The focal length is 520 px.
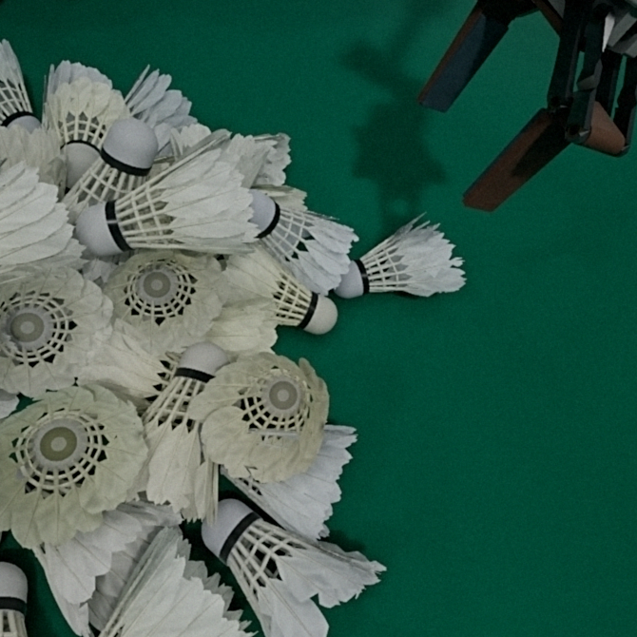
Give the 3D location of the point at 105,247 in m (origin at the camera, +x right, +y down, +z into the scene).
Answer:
(-0.104, -0.035, 0.254)

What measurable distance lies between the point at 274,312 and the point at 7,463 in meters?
0.16

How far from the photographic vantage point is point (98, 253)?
257 millimetres

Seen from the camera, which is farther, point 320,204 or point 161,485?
point 320,204

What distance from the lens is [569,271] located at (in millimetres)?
456

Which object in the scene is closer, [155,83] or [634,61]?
[634,61]

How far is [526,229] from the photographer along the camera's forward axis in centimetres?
47.3

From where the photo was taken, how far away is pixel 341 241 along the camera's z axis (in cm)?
34.1

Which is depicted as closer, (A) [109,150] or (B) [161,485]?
(B) [161,485]

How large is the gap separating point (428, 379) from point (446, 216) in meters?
0.17

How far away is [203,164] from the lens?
0.775 ft

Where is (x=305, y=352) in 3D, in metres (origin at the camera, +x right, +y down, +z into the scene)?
(-0.008, 0.022, 0.349)

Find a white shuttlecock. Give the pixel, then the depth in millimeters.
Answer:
[416, 256], 361 millimeters

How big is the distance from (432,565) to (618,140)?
0.23m

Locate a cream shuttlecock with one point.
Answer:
(231, 378)

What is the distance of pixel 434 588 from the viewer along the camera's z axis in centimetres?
28.9

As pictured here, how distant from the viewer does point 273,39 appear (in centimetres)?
55.2

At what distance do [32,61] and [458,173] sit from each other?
39.5 centimetres

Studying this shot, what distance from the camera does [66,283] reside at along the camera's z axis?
10.27 inches
